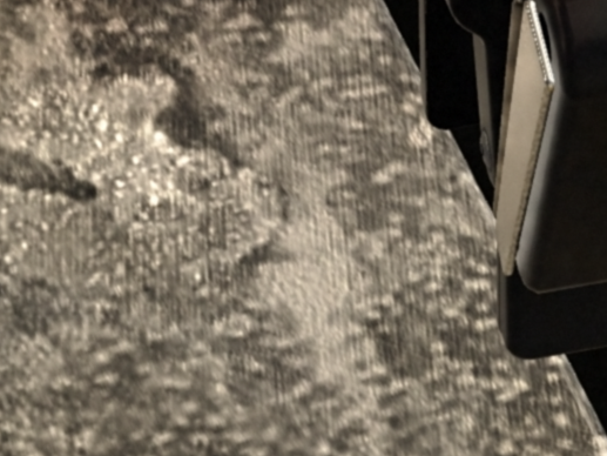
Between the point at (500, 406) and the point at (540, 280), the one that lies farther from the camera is the point at (500, 406).
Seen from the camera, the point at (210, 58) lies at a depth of 61.7cm.
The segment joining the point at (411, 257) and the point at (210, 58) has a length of 6.4cm.
